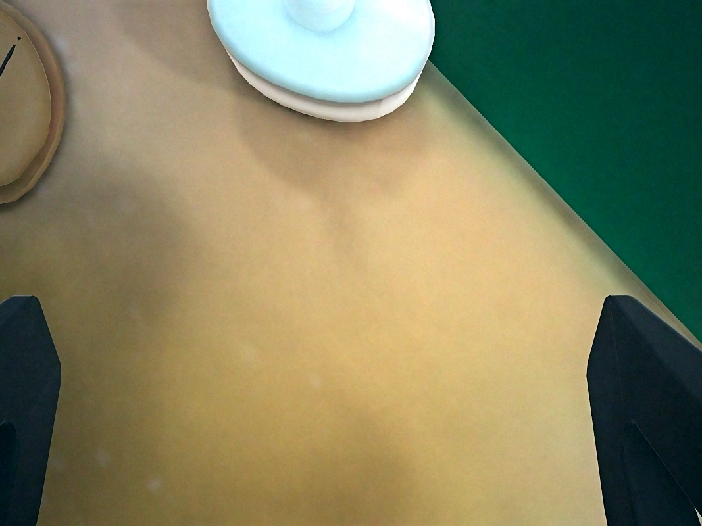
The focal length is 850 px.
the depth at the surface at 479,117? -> It's roughly 190 millimeters from the lens.
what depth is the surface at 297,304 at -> Around 190 millimeters.
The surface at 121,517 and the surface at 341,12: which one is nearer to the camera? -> It looks like the surface at 341,12 is nearer.
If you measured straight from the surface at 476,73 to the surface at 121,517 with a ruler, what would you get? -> That's roughly 131 millimeters.
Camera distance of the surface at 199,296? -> 190 millimeters or so.
